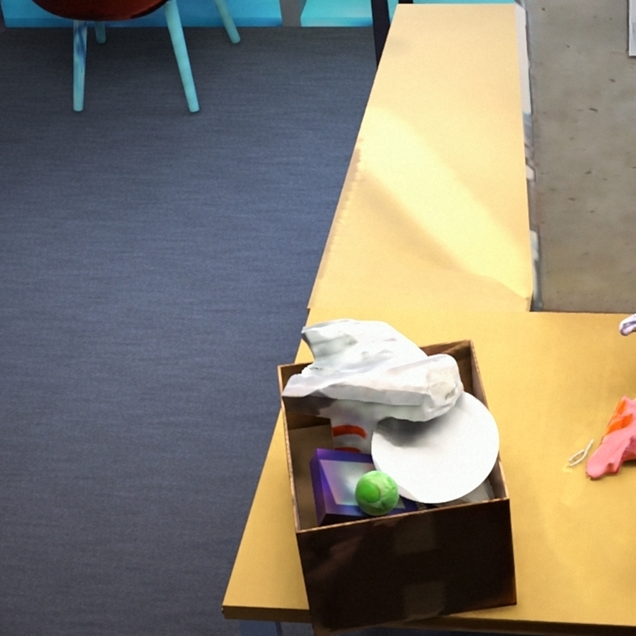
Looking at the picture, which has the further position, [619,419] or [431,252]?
[431,252]

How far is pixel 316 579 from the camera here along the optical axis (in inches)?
157.93

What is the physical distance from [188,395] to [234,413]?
0.506 ft

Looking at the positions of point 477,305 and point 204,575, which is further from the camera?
point 204,575

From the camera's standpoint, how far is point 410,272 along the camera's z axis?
16.266 ft

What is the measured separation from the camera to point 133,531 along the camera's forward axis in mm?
5488

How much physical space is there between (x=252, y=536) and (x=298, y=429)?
22.7 cm

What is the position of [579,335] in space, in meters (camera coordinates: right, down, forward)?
(0.546, 0.037, 4.715)

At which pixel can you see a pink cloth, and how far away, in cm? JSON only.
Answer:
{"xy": [614, 445], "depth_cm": 435.6}

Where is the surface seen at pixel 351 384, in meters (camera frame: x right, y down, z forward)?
(0.060, 0.120, 4.065)

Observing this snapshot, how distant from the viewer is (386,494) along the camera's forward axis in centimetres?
397.3

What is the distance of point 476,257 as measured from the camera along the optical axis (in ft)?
16.32

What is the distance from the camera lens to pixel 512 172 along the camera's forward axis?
522.4 cm

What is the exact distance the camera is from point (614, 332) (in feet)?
15.45

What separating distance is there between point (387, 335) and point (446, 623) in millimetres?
547

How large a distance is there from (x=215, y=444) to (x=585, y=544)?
1682 millimetres

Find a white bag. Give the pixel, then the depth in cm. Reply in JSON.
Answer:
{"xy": [344, 391], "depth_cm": 407.8}

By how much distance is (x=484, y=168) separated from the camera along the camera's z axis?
5.25 meters

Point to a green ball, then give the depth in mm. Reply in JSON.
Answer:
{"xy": [370, 489], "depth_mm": 3973}

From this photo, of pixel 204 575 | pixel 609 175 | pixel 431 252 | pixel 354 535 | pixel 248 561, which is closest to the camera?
pixel 354 535
